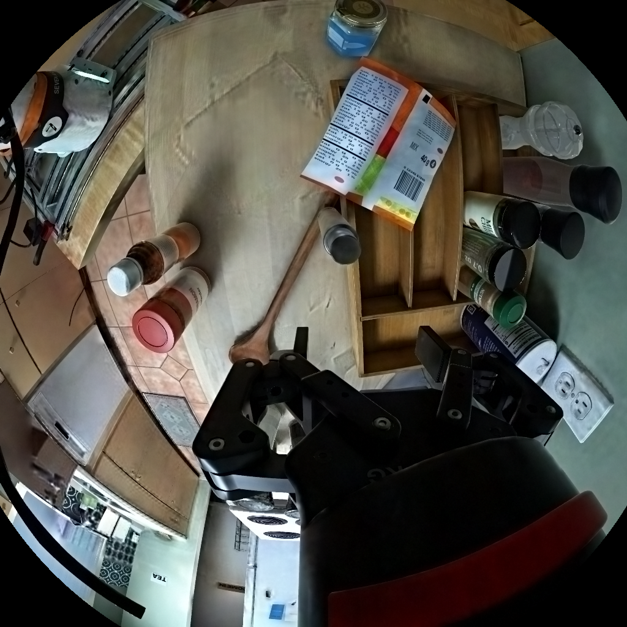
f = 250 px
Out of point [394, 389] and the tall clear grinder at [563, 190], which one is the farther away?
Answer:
tall clear grinder at [563, 190]
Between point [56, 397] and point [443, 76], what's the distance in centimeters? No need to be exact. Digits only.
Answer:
192
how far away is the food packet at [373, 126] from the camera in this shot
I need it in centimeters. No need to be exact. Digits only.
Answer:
17
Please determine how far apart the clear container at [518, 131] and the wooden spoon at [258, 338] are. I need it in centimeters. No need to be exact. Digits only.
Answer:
44
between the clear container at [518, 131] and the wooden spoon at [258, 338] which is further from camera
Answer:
wooden spoon
